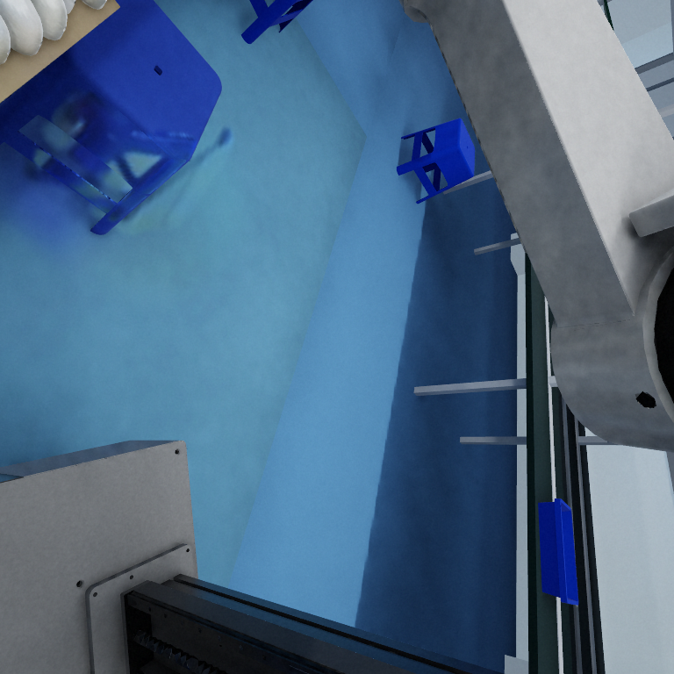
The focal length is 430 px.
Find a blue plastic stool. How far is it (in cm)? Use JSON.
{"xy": [117, 98], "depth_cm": 82.1}
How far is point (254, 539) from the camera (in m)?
1.457
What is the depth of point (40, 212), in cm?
106.6
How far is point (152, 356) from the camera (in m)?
1.251
